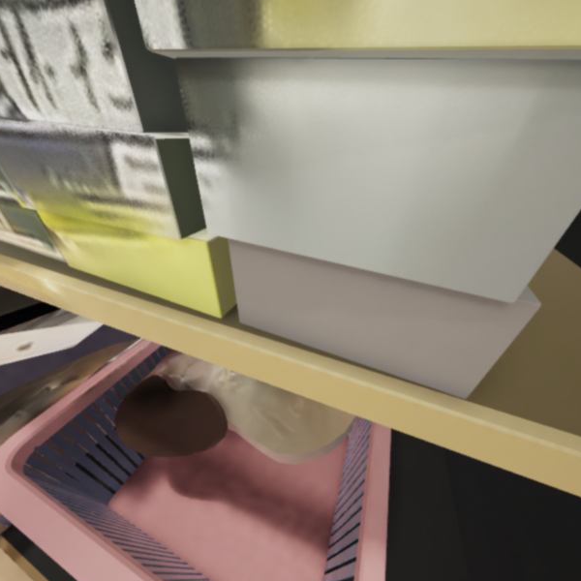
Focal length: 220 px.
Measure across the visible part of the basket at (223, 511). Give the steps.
Real size ≈ 29.2 cm
Edges: (4, 441), (385, 579)
Apparent size = √((385 - 4)² + (579 - 441)²) = 405 px
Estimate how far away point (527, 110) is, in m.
0.029
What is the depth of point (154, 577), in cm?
13.4
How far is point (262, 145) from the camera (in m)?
0.043
